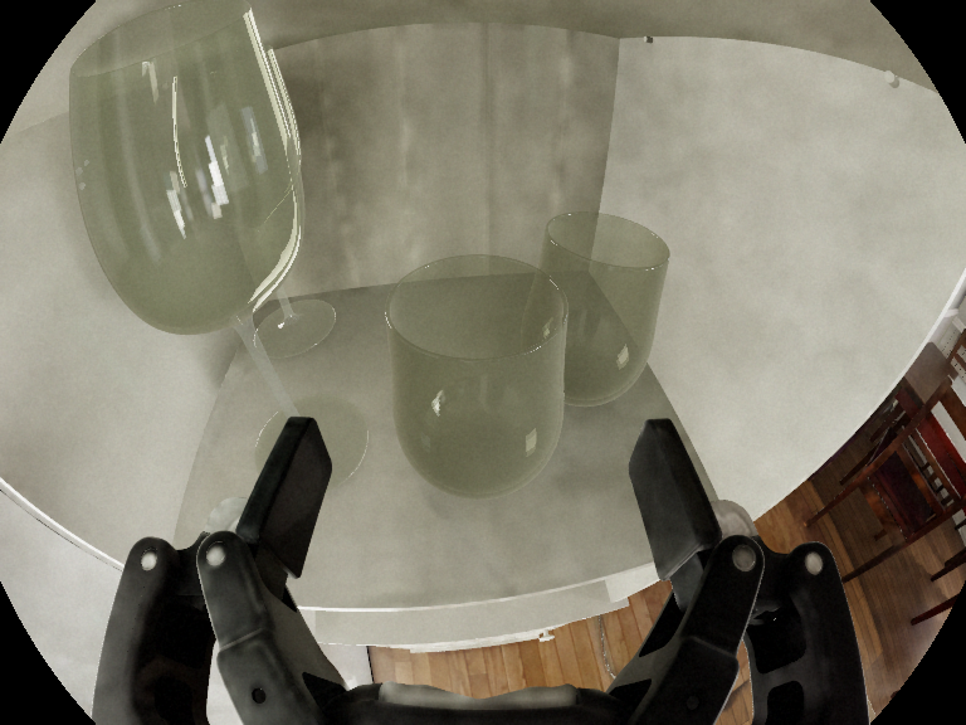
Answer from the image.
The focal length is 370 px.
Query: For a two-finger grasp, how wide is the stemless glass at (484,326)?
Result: 66 millimetres
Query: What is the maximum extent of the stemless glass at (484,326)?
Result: 110 millimetres
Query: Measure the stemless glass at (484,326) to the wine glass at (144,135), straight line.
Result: 171 millimetres
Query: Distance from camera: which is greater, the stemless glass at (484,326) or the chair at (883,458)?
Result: the chair
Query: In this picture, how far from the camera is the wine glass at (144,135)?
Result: 52 millimetres
